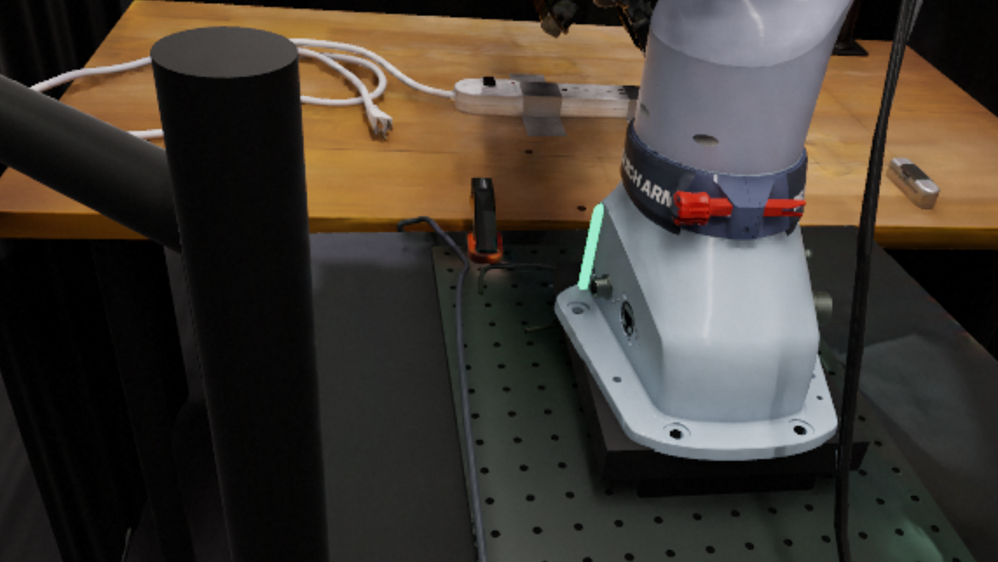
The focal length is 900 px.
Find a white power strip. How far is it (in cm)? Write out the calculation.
Location: (468, 102)
Endpoints: (452, 94), (523, 97)
Span in the image = sqrt((523 - 452)**2 + (97 - 94)**2) = 71 px
Actual span ~ 8.5 cm
Depth = focal length * actual span / span in the image = 900 * 8.5 / 71 = 107.7 cm
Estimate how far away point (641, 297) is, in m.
0.559
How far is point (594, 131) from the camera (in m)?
1.075
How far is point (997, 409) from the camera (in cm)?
69.5
